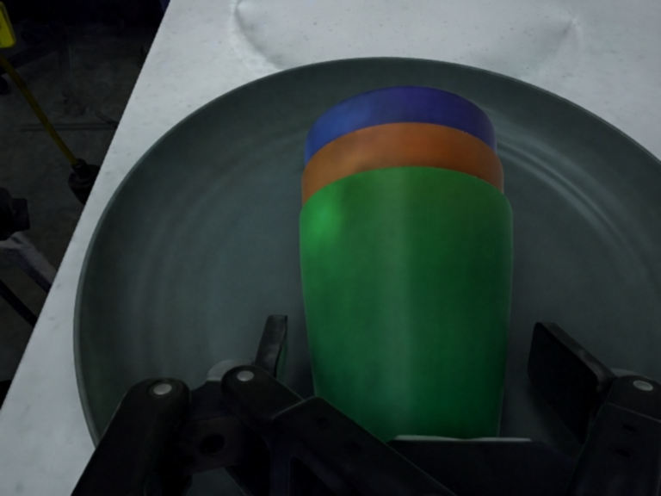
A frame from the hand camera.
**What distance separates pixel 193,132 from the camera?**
21.7 cm

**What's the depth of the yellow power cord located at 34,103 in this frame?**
55.4 cm

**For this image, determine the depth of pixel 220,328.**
18.5 cm

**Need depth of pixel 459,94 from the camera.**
24.9 cm

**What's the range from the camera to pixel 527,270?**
20.3 cm

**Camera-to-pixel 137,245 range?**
19.1 cm

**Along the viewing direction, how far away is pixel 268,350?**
12.8 cm

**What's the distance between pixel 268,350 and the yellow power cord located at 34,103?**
58.4 cm

